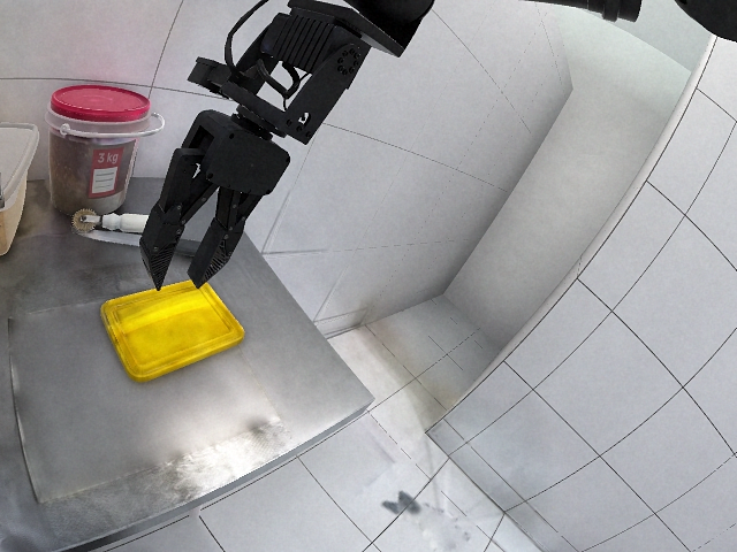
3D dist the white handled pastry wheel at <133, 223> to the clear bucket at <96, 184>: 8.6cm
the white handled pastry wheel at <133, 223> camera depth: 40.3cm
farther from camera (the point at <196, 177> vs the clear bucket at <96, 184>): The clear bucket at <96, 184>
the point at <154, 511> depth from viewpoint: 18.3cm
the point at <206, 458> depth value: 24.8cm
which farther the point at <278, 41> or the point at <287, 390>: The point at <287, 390>
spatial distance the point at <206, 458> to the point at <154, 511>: 7.4cm
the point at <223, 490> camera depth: 24.9cm
